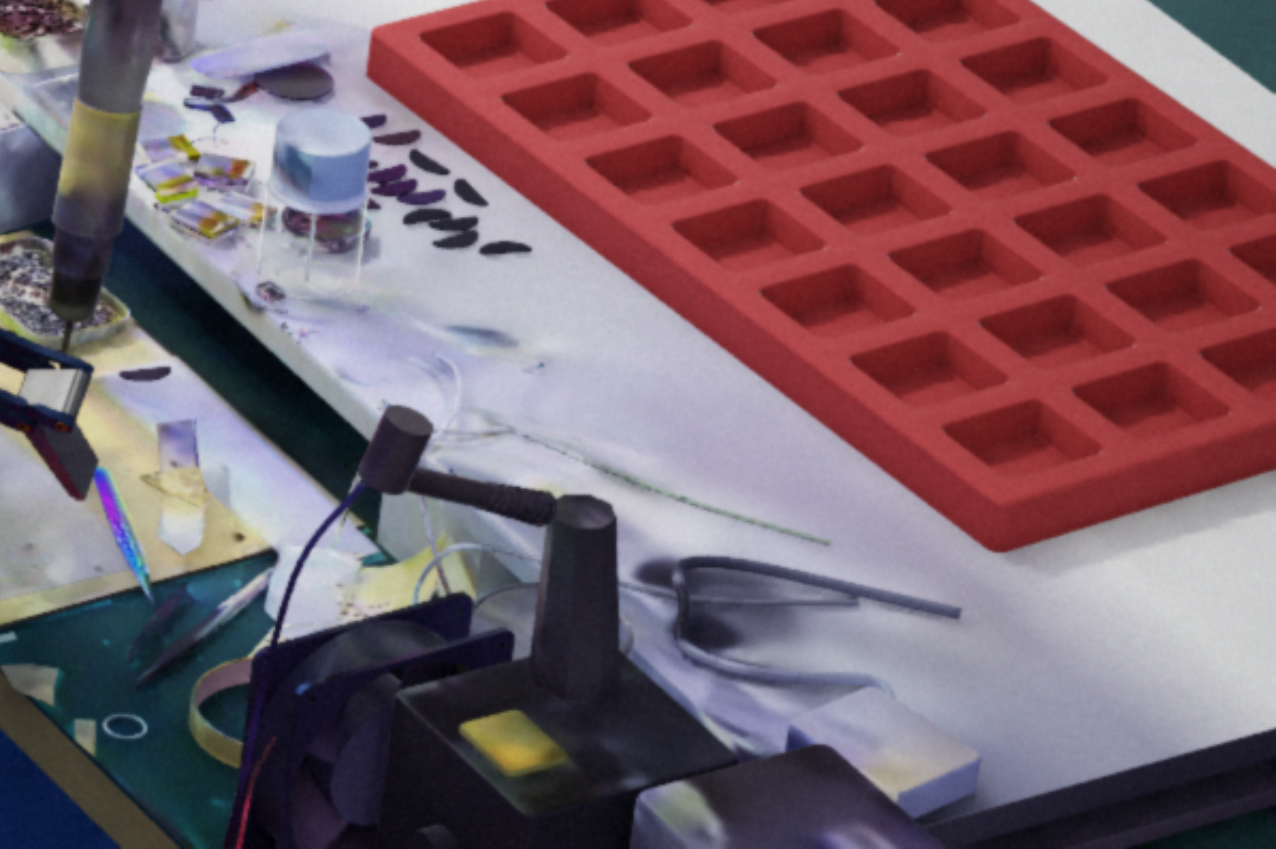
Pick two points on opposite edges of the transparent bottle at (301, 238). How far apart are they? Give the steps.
Real span ≈ 5.2 cm
Opposite edges: (260, 234), (362, 245)
Apparent span = √((362 - 260)² + (245 - 234)²) = 103 px
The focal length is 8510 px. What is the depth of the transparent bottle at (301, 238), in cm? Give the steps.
Distance = focal length · real span / apparent span = 8510 · 5.2 / 103 = 429.6 cm
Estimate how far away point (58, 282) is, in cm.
435.3
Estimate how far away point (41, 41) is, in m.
4.49
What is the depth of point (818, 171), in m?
4.42
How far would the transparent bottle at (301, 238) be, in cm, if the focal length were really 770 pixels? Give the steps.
Distance = focal length · real span / apparent span = 770 · 5.2 / 103 = 38.9 cm
